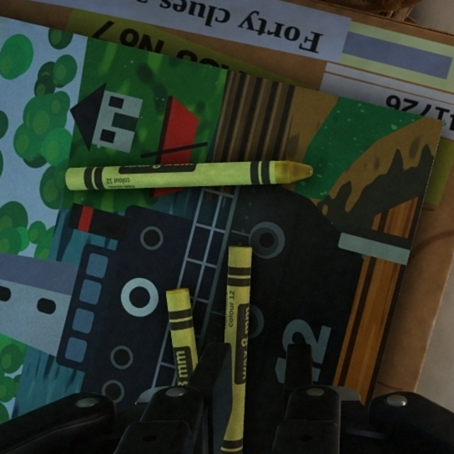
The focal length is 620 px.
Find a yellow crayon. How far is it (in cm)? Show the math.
Location: (103, 178)
Edges: (65, 178), (312, 171)
Apparent span = √((312 − 65)² + (178 − 171)²) = 247 px
True span ≈ 8.8 cm
Depth = focal length × true span ÷ apparent span = 620 × 8.8 ÷ 247 = 22.1 cm
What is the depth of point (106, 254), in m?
0.23
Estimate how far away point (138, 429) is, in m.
0.12
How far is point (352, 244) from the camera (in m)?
0.22
